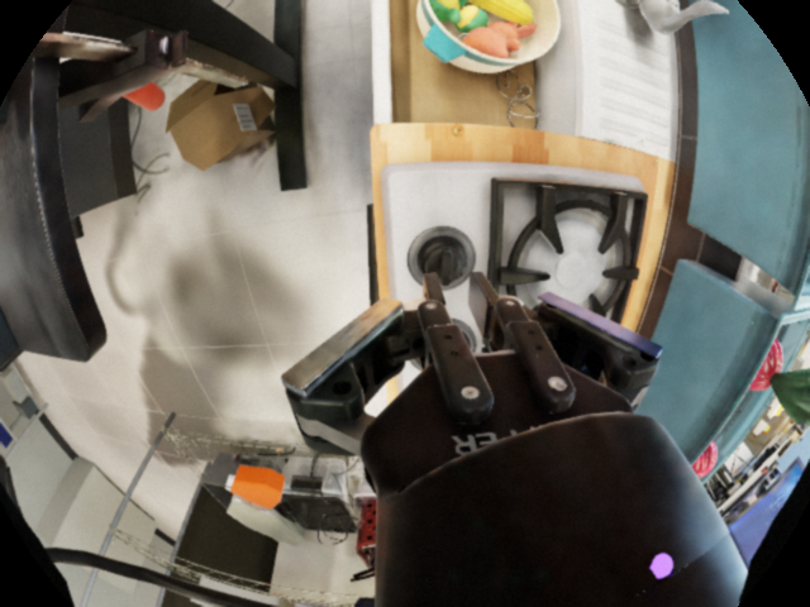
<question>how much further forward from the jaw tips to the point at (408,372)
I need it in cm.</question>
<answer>Around 5.6 centimeters to go.</answer>
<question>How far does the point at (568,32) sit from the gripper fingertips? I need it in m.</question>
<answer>It measures 0.248 meters.</answer>
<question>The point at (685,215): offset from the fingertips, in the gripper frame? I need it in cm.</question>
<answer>You'd move 23.0 centimeters to the right, 5.3 centimeters up and 4.3 centimeters forward.</answer>
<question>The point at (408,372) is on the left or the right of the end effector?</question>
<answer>It's left for the point at (408,372).</answer>
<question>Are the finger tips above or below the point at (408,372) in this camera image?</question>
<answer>The finger tips appear above the point at (408,372) in the camera image.</answer>
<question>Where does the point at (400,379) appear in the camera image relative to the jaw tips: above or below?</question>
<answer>In the camera image, the point at (400,379) is below the jaw tips.</answer>
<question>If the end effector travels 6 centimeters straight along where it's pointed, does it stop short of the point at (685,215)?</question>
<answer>no</answer>
